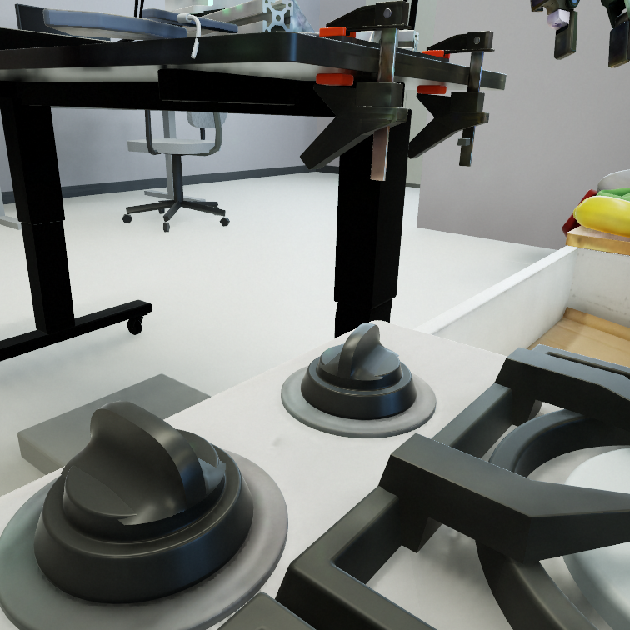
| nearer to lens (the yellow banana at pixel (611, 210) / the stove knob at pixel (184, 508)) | The stove knob. |
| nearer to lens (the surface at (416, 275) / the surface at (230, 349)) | The surface at (230, 349). |
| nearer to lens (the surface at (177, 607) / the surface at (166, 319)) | The surface at (177, 607). |
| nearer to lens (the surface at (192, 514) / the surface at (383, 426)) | The surface at (192, 514). |
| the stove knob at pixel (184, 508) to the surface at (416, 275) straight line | 238.4 cm. |
